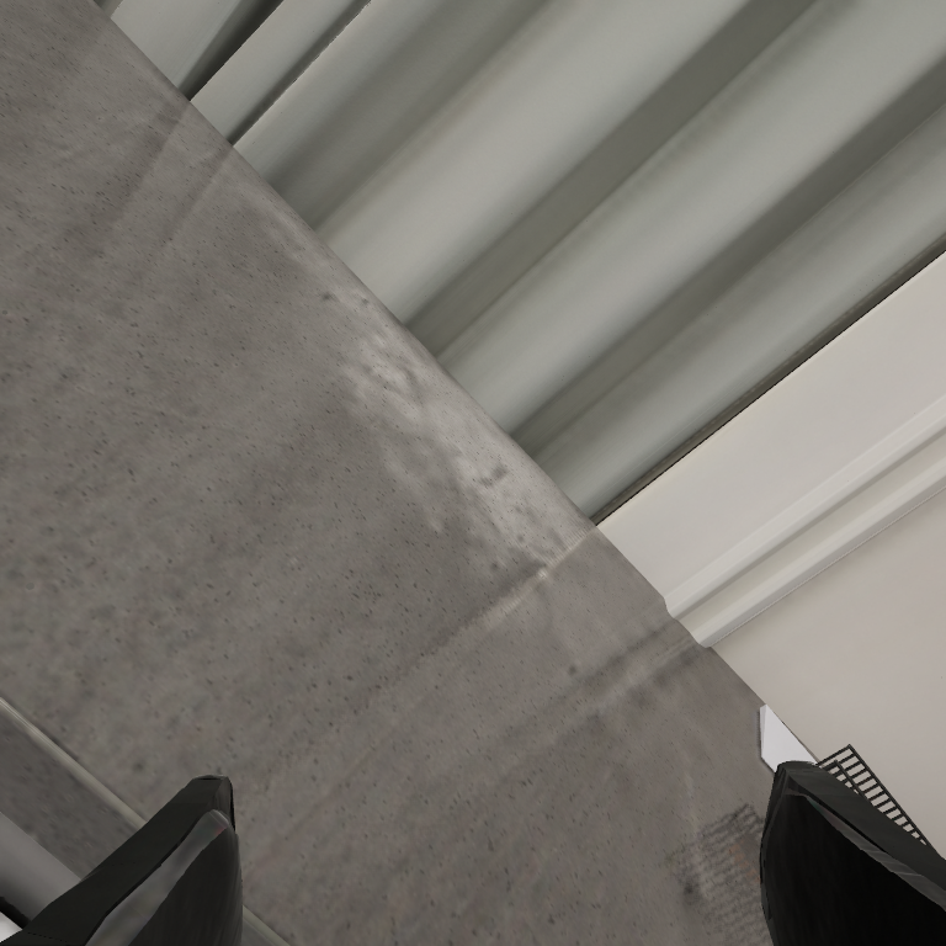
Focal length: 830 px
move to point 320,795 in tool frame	7 centimeters to the left, then 15 centimeters down, then 21 centimeters forward
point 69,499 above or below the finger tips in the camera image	above
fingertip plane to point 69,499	24 centimeters
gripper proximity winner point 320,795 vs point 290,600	point 320,795
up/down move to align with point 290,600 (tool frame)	10 centimeters down
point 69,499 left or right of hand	left
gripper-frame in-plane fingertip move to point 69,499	17 centimeters to the left, then 3 centimeters down
